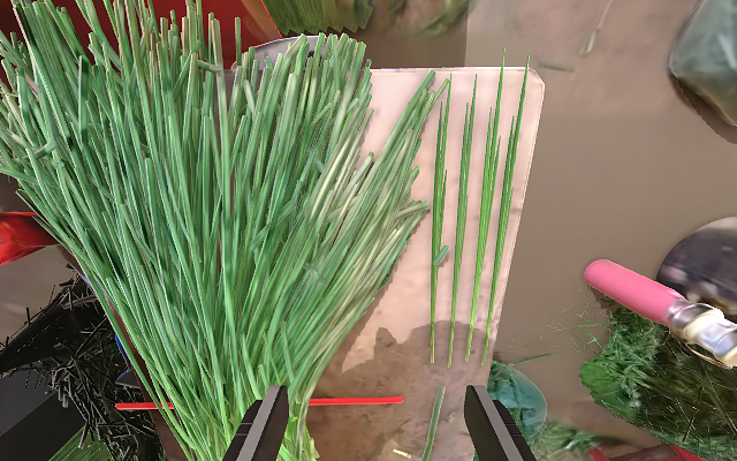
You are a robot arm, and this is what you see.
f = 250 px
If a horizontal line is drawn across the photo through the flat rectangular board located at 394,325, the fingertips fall below it.
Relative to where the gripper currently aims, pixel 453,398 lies 10.6 centimetres right and 18.5 centimetres down.
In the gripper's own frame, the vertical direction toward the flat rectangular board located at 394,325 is down.
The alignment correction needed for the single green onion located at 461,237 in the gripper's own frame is 9.0 centimetres right and 3.7 centimetres up.
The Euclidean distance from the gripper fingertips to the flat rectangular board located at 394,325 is 16.2 centimetres.
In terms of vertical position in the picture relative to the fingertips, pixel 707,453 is further down.
